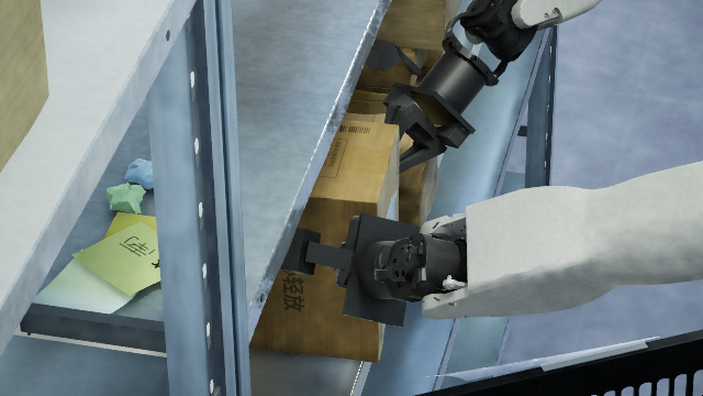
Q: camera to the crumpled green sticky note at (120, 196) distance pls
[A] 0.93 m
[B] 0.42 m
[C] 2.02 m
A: C
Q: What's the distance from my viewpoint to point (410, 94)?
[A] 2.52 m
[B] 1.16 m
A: A
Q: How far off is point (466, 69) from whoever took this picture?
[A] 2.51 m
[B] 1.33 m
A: A
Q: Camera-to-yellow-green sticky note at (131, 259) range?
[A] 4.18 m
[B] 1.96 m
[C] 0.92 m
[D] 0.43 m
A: B
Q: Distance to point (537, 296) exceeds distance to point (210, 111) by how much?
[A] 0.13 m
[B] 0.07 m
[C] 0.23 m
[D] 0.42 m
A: D
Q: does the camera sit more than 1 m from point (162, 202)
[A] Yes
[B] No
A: A
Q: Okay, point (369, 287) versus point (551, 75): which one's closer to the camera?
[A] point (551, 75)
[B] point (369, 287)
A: B
